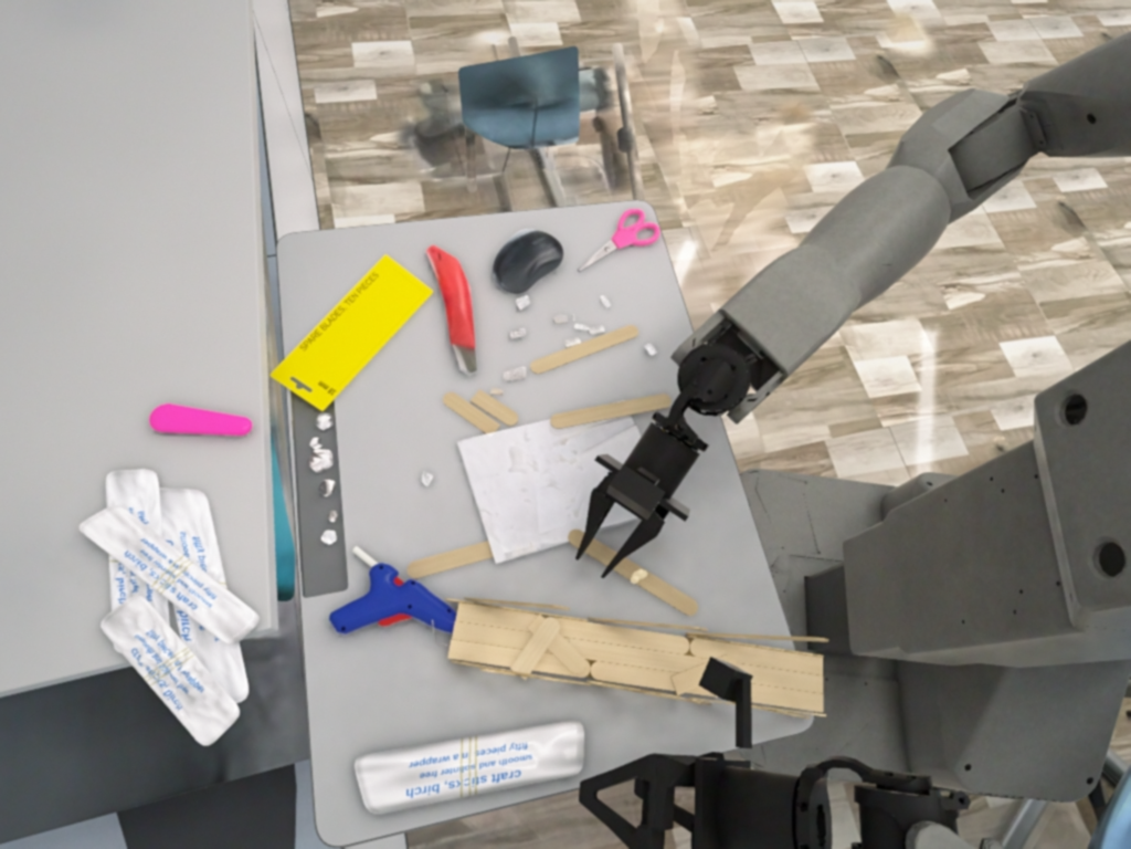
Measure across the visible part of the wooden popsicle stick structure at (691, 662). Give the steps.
True span ≈ 39.0 cm
Opposite edges: (453, 633), (822, 678)
Span in the image = sqrt((822 - 453)^2 + (678 - 633)^2) = 372 px
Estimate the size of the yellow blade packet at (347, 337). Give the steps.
True span ≈ 21.1 cm
Opposite edges: (296, 393), (409, 272)
Span in the image = sqrt((409 - 296)^2 + (393 - 272)^2) = 166 px
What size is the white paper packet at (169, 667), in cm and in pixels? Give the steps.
True span ≈ 13.7 cm
Opposite edges: (117, 607), (225, 731)
Span in the image = sqrt((225 - 117)^2 + (731 - 607)^2) = 164 px
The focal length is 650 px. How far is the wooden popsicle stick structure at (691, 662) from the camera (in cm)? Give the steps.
Distance from the camera = focal length * true span / span in the image = 650 * 39.0 / 372 = 68.1 cm
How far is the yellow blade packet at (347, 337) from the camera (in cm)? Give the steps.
Distance from the camera = focal length * true span / span in the image = 650 * 21.1 / 166 = 82.6 cm
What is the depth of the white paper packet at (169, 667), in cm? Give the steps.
Distance from the camera = focal length * true span / span in the image = 650 * 13.7 / 164 = 54.3 cm
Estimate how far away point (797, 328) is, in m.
0.611
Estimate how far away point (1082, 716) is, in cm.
91.3
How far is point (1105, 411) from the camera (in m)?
0.490
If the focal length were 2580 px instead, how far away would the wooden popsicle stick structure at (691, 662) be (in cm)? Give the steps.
Distance from the camera = focal length * true span / span in the image = 2580 * 39.0 / 372 = 270.5 cm
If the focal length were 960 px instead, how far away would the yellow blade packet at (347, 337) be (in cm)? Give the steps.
Distance from the camera = focal length * true span / span in the image = 960 * 21.1 / 166 = 122.0 cm
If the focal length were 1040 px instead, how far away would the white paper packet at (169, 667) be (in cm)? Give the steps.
Distance from the camera = focal length * true span / span in the image = 1040 * 13.7 / 164 = 86.9 cm
